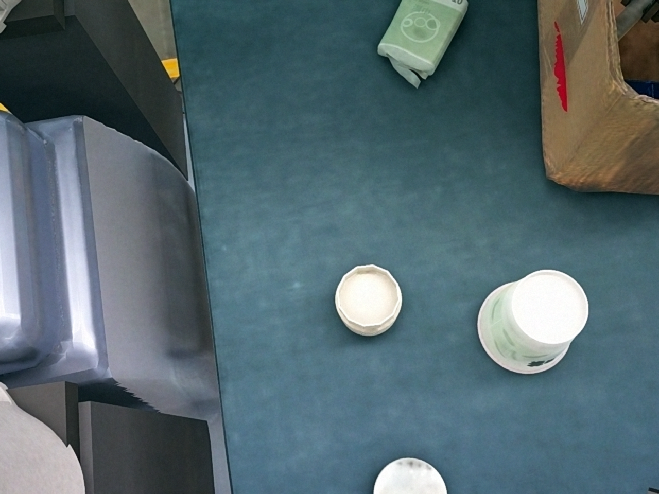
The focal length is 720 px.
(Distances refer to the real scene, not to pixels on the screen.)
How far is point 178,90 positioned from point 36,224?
921 millimetres

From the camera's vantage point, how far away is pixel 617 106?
456 mm

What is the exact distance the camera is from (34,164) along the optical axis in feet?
2.117

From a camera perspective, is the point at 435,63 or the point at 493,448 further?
the point at 435,63

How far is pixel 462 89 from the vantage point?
2.070ft

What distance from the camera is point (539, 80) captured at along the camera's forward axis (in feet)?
2.064

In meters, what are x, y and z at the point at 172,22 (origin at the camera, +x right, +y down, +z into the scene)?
(-0.146, -0.209, 0.668)

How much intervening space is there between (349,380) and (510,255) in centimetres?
16.6

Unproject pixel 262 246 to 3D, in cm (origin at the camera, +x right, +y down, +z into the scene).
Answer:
(-5.6, 0.0, 60.3)

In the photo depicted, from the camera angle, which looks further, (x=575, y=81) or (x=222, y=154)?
(x=222, y=154)

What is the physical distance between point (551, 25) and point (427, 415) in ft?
1.097

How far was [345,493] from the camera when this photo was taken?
0.546 metres

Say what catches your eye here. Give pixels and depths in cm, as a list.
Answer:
- white container [371,308]: 55.0 cm
- pack [413,28]: 62.5 cm

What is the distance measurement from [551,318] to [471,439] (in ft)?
0.404

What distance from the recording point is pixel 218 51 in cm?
65.5

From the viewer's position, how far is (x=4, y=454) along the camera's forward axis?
47.6 centimetres

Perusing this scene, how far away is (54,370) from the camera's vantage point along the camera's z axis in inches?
24.92

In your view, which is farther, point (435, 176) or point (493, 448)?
point (435, 176)
